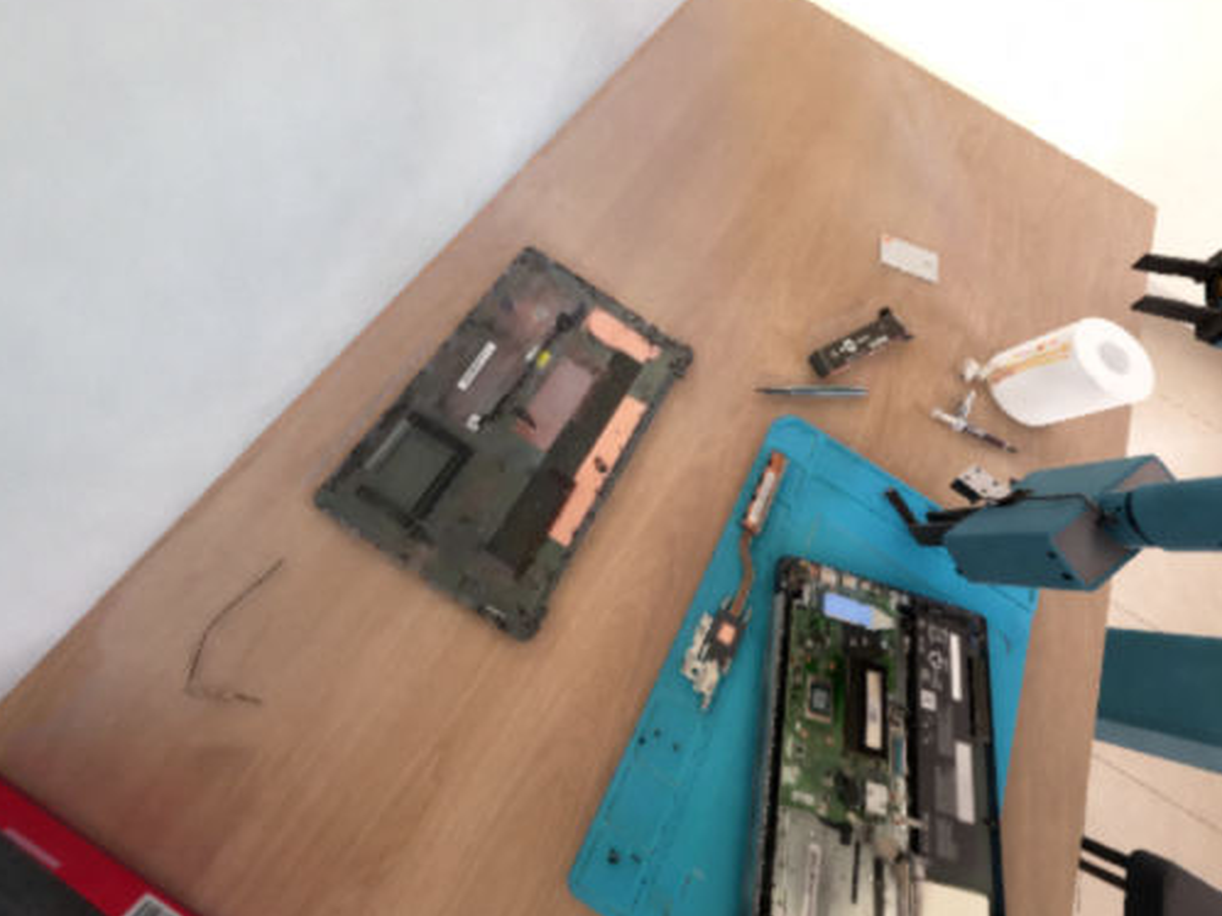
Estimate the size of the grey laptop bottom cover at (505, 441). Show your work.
Real size ≈ 36.0 cm
Endpoints: (418, 573), (605, 293)
Size in pixels = √((605 - 418)² + (573 - 293)²) = 337 px
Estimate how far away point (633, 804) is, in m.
0.385
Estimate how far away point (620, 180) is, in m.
0.608
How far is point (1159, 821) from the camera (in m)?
1.201
